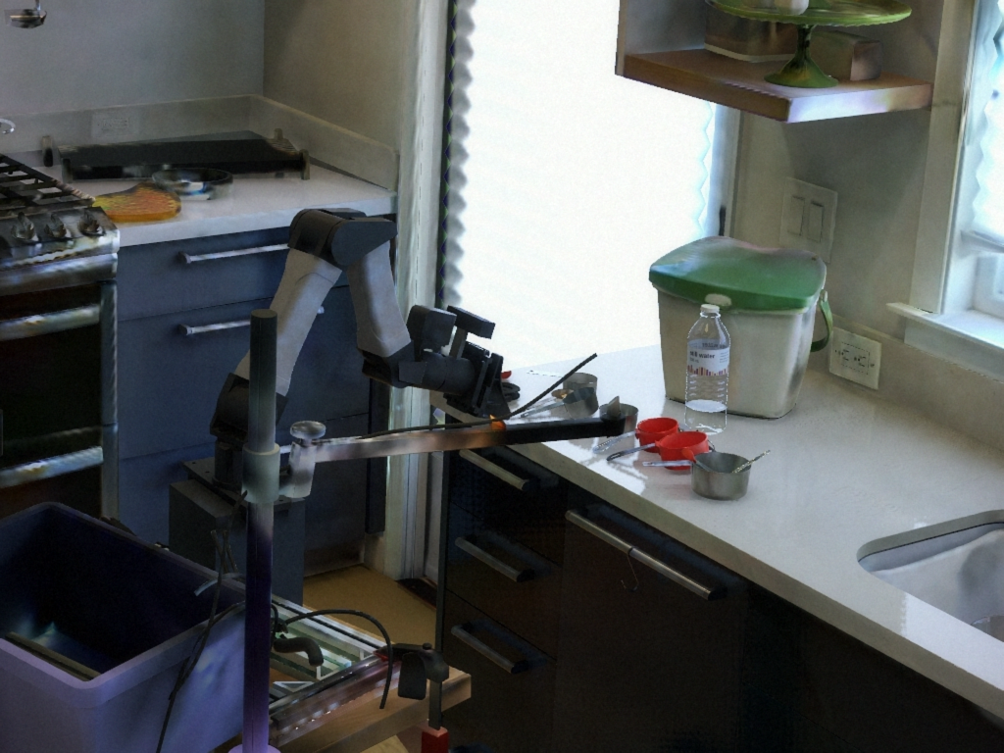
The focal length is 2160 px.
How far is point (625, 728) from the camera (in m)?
3.23
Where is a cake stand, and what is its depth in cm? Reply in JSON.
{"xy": [877, 10], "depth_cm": 329.8}
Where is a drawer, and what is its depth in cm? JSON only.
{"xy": [505, 579], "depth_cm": 344.4}
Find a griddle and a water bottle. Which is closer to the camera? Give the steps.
Griddle: at (234, 155), depth: about 485.8 cm
Water bottle: at (700, 358), depth: about 330.4 cm
Comparison: 330.4 < 485.8
Answer: water bottle
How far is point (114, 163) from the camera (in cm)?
476.8
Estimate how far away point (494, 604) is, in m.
3.48
